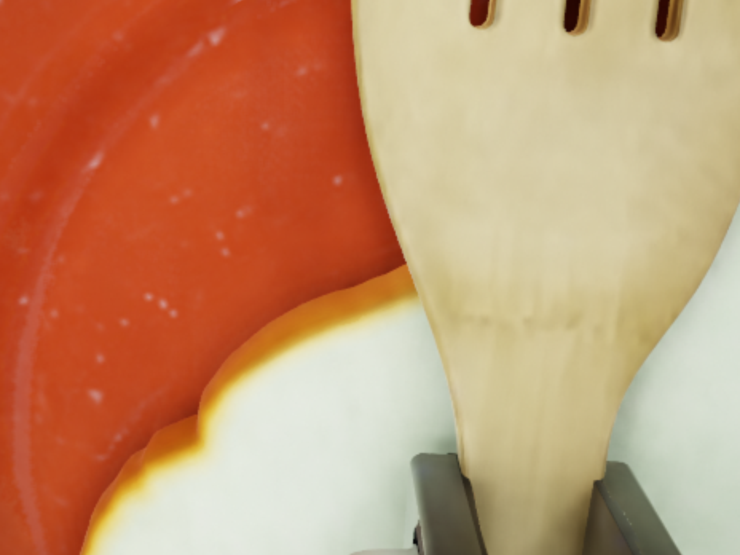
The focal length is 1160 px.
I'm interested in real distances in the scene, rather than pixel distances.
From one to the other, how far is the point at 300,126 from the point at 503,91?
4.1cm

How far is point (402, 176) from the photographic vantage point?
0.153 metres

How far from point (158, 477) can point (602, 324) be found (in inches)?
2.80

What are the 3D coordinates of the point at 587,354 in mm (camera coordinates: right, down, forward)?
(30, 11, 159)

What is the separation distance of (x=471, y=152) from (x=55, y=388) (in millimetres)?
84

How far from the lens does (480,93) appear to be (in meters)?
0.152

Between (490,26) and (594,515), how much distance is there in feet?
0.223

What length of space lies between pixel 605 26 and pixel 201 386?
88 mm

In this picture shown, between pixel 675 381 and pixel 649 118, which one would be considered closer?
pixel 649 118

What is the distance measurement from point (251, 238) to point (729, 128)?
7.5cm

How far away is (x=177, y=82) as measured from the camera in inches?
6.99

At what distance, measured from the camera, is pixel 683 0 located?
0.150 meters

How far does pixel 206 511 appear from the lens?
0.178 meters

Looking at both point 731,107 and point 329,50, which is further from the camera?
point 329,50

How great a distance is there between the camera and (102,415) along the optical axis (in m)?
0.193

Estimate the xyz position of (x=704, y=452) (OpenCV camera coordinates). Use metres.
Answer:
(0.051, 0.027, 0.177)

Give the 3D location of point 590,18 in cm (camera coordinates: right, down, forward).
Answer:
(2.8, -3.3, 15.0)

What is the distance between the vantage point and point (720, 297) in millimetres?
170

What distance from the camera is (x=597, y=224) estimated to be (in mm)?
155

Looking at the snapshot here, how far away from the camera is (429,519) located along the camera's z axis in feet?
0.488

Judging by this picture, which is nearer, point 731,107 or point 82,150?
point 731,107
